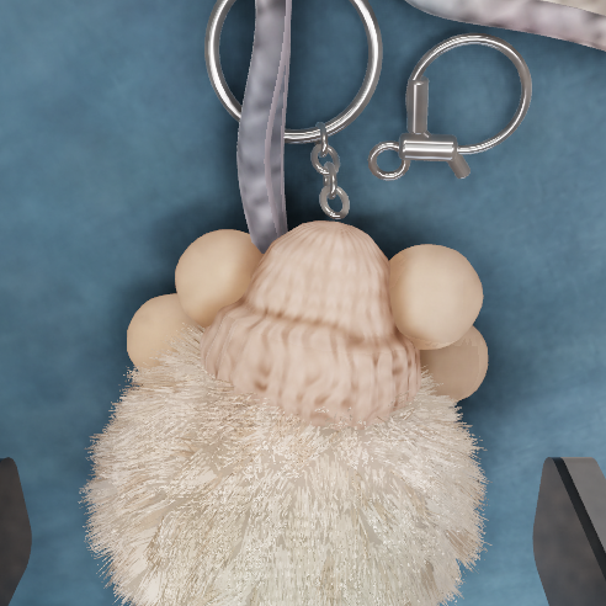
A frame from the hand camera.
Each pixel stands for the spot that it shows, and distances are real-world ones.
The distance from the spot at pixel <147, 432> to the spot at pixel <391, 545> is four centimetres.
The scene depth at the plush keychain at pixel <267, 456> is eleven centimetres.
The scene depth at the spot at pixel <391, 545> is eleven centimetres.
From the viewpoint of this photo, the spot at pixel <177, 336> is thirteen centimetres away.
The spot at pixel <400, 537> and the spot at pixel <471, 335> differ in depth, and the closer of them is the spot at pixel <400, 537>.
